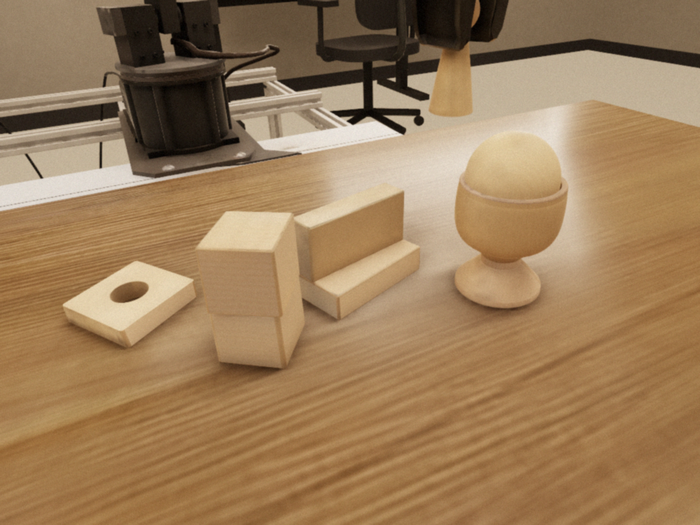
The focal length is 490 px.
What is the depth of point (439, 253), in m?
0.281
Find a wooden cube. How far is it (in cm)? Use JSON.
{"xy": [238, 284], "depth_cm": 18.3}
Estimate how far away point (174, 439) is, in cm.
17.8
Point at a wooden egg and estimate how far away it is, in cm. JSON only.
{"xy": [528, 158], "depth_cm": 20.2}
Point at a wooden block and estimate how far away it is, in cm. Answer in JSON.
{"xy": [360, 234], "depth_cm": 24.2}
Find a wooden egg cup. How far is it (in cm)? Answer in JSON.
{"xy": [505, 236], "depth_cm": 21.2}
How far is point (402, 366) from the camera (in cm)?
20.5
